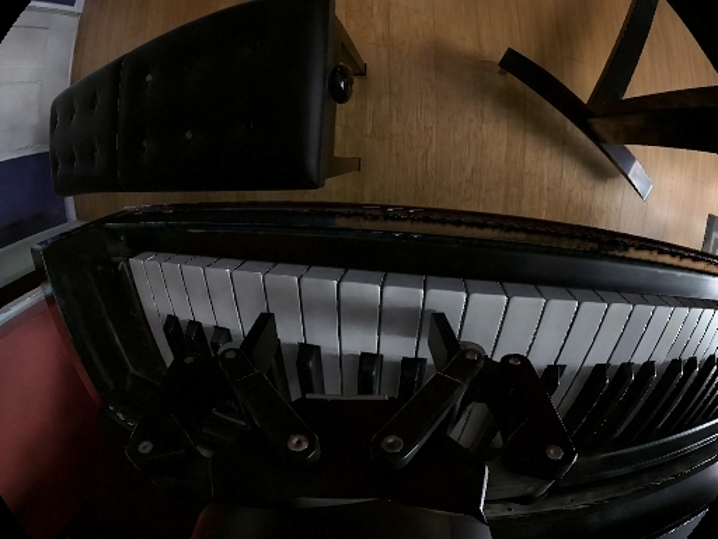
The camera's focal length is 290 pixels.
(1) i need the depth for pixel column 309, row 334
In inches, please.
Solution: Roughly 7.1 in.
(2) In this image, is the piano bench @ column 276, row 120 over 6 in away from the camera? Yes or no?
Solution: Yes.
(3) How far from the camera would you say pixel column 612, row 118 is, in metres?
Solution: Its depth is about 0.419 m.
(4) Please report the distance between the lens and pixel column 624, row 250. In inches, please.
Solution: Its depth is about 5.9 in.
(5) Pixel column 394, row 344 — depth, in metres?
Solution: 0.170 m.
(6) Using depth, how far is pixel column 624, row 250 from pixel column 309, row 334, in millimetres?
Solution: About 234 mm.
